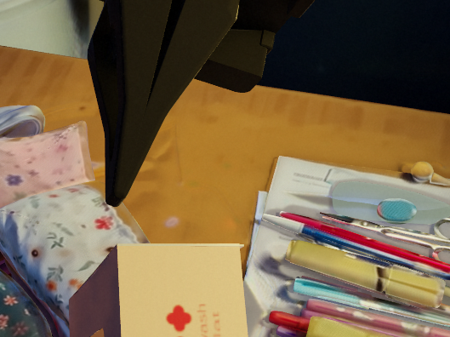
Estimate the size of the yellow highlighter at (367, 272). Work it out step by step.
Physical size ≈ 11.6 cm
Edges: (287, 248), (443, 295)
Size in the image = √((443 - 287)² + (295 - 248)²) = 163 px
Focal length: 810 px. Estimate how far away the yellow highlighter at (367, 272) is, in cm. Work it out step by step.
Depth = focal length · physical size / size in the image = 810 · 11.6 / 163 = 57.6 cm
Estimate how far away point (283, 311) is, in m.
0.605
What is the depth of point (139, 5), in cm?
28.0
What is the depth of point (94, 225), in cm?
54.9
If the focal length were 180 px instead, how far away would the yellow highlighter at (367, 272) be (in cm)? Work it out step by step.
Depth = focal length · physical size / size in the image = 180 · 11.6 / 163 = 12.8 cm
